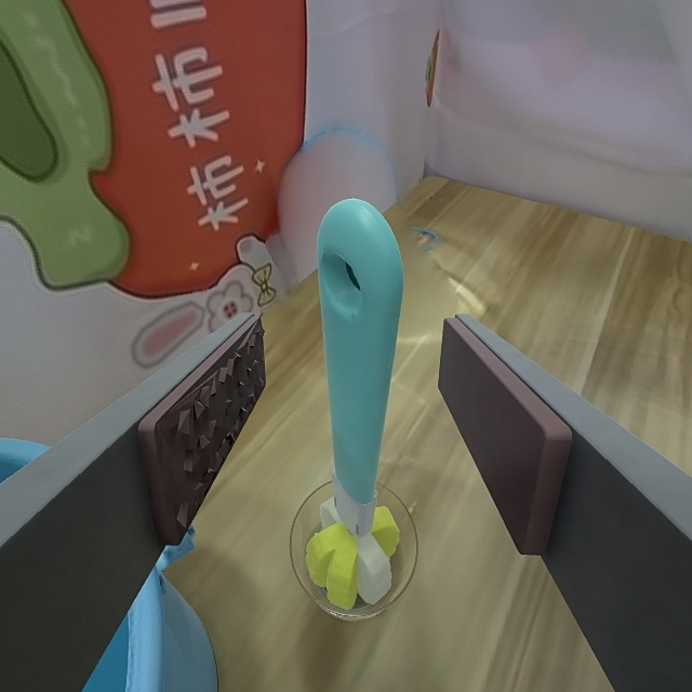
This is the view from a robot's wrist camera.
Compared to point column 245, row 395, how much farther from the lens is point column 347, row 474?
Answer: ~52 millimetres.
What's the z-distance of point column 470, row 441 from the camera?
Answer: ~71 millimetres.
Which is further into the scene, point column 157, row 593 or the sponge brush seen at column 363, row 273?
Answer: Point column 157, row 593.
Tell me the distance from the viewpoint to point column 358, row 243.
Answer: ~63 millimetres.
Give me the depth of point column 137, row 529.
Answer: ~44 millimetres.
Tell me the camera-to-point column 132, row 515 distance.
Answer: ~43 millimetres.
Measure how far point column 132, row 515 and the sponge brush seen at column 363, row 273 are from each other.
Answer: ~48 millimetres.
